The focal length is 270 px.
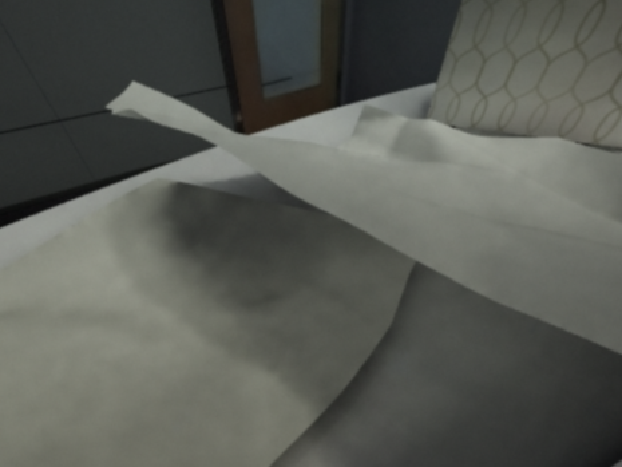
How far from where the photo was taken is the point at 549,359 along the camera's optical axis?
0.07m

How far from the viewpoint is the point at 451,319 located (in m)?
0.08

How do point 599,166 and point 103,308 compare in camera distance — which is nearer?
point 103,308

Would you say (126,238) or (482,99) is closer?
(126,238)

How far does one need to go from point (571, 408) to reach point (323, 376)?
0.182 feet

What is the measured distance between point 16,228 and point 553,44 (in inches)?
11.16

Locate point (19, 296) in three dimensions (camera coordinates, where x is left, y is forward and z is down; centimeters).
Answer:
(10.3, 8.3, 2.2)

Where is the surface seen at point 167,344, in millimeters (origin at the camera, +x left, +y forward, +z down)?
(38, 64, 29)

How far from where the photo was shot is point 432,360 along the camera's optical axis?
7.2cm

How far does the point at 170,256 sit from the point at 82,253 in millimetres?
38

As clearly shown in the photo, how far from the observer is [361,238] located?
0.11 metres

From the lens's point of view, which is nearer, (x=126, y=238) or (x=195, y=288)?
(x=195, y=288)

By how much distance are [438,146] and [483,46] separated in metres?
0.09

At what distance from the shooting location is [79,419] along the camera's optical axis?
53mm

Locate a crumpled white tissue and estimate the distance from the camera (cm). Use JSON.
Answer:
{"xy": [602, 232], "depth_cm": 7.2}

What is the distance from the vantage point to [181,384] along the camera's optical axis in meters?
0.06

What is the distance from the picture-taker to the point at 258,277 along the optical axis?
0.09 m

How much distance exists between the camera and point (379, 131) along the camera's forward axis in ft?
0.57
